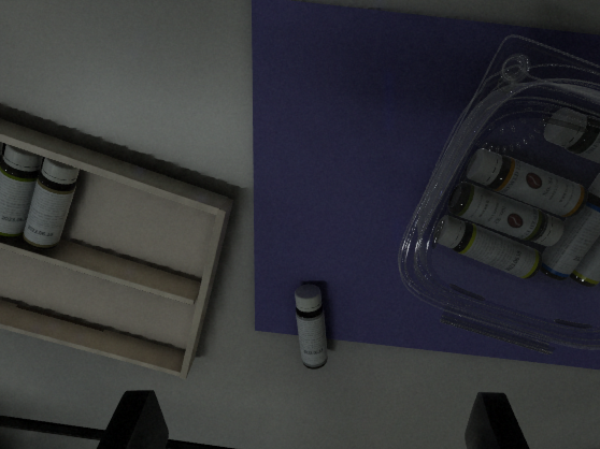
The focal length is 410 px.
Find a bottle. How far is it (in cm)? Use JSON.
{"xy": [313, 319], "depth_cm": 33.3}
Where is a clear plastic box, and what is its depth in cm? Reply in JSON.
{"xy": [513, 265], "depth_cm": 25.1}
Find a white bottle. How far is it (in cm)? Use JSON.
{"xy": [43, 225], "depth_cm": 30.1}
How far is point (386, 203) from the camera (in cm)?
30.3
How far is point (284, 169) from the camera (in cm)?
29.4
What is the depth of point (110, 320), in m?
0.38
